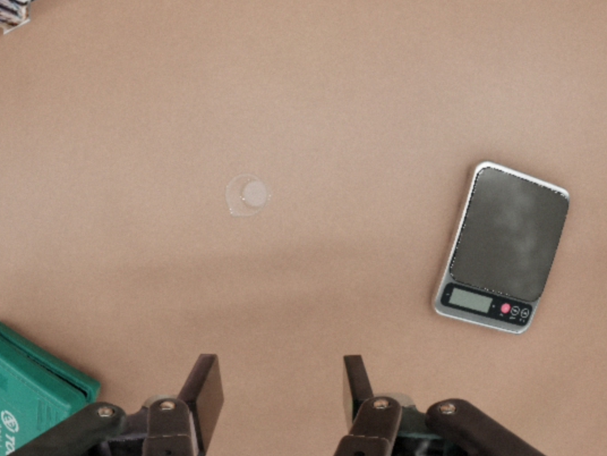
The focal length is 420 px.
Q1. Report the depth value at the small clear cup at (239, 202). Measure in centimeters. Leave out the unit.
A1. 51.0

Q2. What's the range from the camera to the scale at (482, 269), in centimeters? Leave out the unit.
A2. 48.6

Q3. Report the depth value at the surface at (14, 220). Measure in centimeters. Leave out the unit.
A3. 56.0

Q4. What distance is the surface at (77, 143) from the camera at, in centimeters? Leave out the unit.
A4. 53.8

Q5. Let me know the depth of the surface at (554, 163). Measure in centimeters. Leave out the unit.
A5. 48.9

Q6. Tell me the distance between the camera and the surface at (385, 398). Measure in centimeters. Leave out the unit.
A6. 11.3

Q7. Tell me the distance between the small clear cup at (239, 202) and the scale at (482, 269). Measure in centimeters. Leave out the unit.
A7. 31.3

